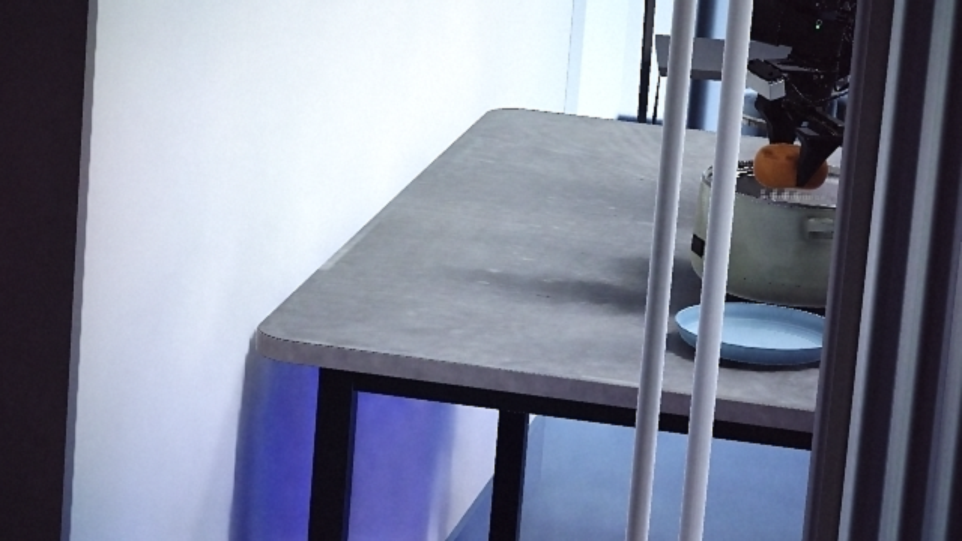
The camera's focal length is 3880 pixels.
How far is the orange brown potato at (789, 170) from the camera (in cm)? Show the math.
Physical size ≈ 5.2 cm
Opposite edges: (789, 187), (791, 144)
Size in pixels = √((791 − 789)² + (187 − 144)²) = 43 px
Distance from the camera = focal length × physical size / size in pixels = 3880 × 5.2 / 43 = 469.2 cm
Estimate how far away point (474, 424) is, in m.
5.85
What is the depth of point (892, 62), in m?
3.44
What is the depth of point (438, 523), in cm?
565.9
